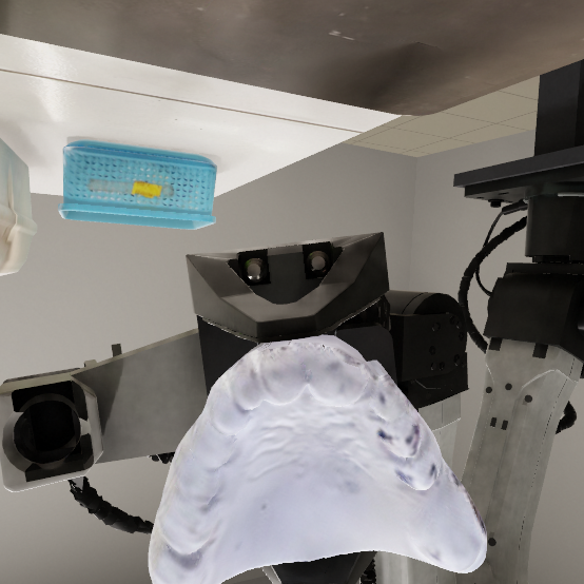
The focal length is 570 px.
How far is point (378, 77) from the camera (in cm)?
29.9
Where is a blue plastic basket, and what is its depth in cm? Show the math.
Pixel: (142, 195)
Endpoints: (63, 178), (214, 190)
Apparent size = √((214 - 63)² + (190 - 178)²) = 151 px
Real size ≈ 13.1 cm
Depth = focal length · real size / apparent size = 570 · 13.1 / 151 = 49.5 cm
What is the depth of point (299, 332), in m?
0.126
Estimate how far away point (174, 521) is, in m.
0.115
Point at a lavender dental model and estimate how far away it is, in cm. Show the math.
Pixel: (346, 474)
Endpoints: (166, 480), (439, 448)
Apparent size = √((439 - 166)² + (480 - 448)²) = 275 px
Real size ≈ 5.7 cm
Depth = focal length · real size / apparent size = 570 · 5.7 / 275 = 11.8 cm
